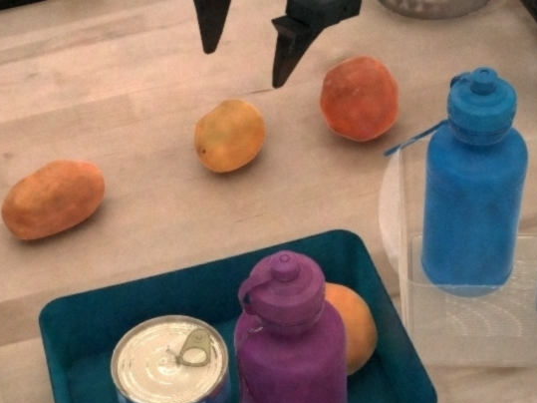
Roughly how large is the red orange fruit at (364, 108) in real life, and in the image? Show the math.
Actual size ≈ 7.4 cm
Edge pixels: (341, 62), (378, 135)
Size in the image = √((378 − 341)² + (135 − 62)²) = 82 px
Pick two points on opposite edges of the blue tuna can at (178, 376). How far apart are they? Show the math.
Actual size ≈ 8.3 cm
Edge pixels: (116, 392), (227, 364)
Size in the image = √((227 − 116)² + (392 − 364)²) = 114 px
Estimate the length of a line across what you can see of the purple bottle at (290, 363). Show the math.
Actual size ≈ 7.0 cm
Edge pixels: (237, 364), (346, 363)
Size in the image = √((346 − 237)² + (364 − 363)²) = 109 px
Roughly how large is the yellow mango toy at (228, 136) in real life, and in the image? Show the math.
Actual size ≈ 7.1 cm
Edge pixels: (199, 159), (260, 112)
Size in the image = √((260 − 199)² + (159 − 112)²) = 77 px
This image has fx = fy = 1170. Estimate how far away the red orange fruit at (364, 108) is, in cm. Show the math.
Depth = focal length × actual size ÷ size in the image = 1170 × 7.4 ÷ 82 = 105.6 cm
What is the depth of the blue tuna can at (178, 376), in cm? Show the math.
Depth = focal length × actual size ÷ size in the image = 1170 × 8.3 ÷ 114 = 85.2 cm
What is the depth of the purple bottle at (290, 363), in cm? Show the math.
Depth = focal length × actual size ÷ size in the image = 1170 × 7.0 ÷ 109 = 75.1 cm
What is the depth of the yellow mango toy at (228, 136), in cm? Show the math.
Depth = focal length × actual size ÷ size in the image = 1170 × 7.1 ÷ 77 = 107.9 cm
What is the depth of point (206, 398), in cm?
83.5
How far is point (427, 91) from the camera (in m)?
1.111
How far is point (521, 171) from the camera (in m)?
0.838
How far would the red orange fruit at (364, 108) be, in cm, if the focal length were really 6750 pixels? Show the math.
Depth = focal length × actual size ÷ size in the image = 6750 × 7.4 ÷ 82 = 609.1 cm
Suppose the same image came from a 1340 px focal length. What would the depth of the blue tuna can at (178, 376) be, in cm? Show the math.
Depth = focal length × actual size ÷ size in the image = 1340 × 8.3 ÷ 114 = 97.6 cm
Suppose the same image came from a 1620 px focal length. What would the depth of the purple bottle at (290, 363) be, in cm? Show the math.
Depth = focal length × actual size ÷ size in the image = 1620 × 7.0 ÷ 109 = 104.0 cm
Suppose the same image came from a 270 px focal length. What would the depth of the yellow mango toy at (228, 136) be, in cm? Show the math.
Depth = focal length × actual size ÷ size in the image = 270 × 7.1 ÷ 77 = 24.9 cm
